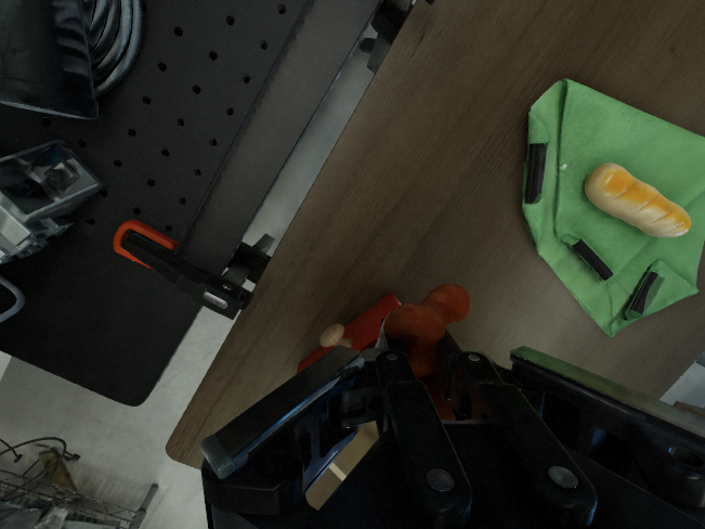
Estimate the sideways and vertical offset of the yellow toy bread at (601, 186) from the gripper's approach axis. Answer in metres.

right: 0.174 metres, then up: 0.072 metres

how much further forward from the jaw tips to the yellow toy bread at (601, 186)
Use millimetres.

118 millimetres

